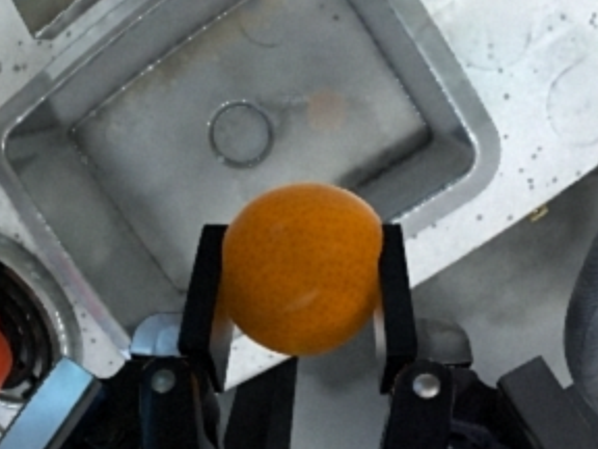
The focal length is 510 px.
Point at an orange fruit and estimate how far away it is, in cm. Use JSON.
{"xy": [308, 298], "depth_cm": 10.3}
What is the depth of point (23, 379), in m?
0.27
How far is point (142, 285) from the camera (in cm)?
31.6
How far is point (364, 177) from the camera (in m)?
0.33
